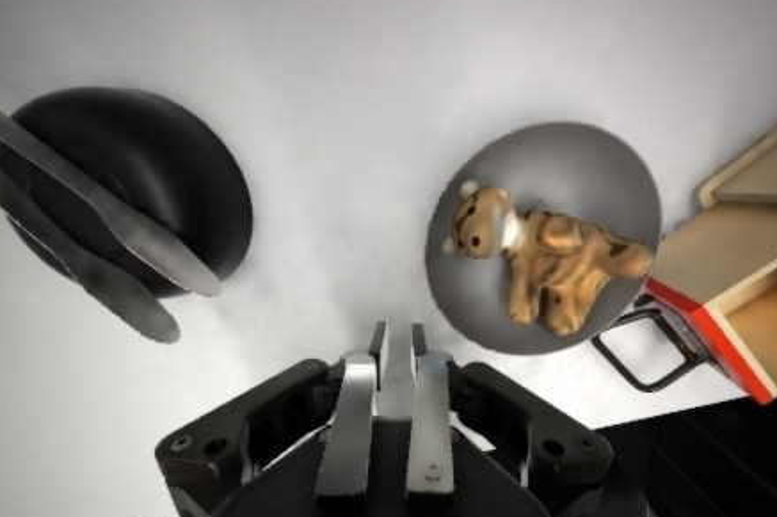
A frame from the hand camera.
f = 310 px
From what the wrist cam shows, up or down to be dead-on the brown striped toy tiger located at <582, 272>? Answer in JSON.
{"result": "up"}
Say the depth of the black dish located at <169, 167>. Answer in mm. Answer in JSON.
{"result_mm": 210}
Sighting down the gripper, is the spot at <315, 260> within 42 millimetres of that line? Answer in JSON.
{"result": false}
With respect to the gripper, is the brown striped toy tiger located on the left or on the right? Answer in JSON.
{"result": "right"}
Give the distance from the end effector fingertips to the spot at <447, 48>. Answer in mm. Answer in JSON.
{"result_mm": 222}
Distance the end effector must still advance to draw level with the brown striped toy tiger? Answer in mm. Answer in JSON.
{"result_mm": 72}
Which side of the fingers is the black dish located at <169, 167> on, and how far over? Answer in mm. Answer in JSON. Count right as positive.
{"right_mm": -157}
